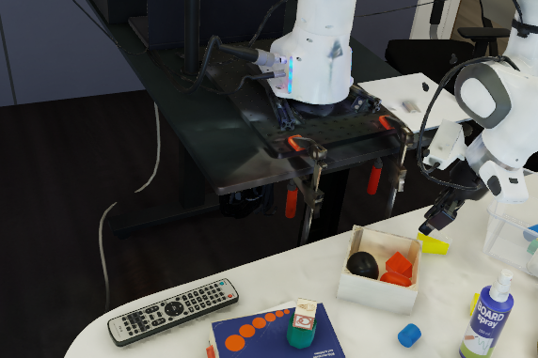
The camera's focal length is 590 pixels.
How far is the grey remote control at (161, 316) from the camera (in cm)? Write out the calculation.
Physical size: about 20.4 cm
Edge pixels: (110, 335), (234, 289)
Apparent size = sqrt((234 - 110)^2 + (335 - 289)^2) = 132 px
Distance = focal length * physical size / apparent size = 590 * 20.4 / 132 = 91.2 cm
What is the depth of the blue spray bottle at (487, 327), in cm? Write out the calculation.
Physical size: about 4.9 cm
Edge pixels: (470, 320), (501, 333)
Apparent size = sqrt((501 - 470)^2 + (333 - 320)^2) = 34 px
Distance = focal length * physical size / apparent size = 590 * 4.9 / 34 = 85.0 cm
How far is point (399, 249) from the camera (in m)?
1.111
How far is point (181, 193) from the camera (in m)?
2.147
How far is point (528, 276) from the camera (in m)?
1.145
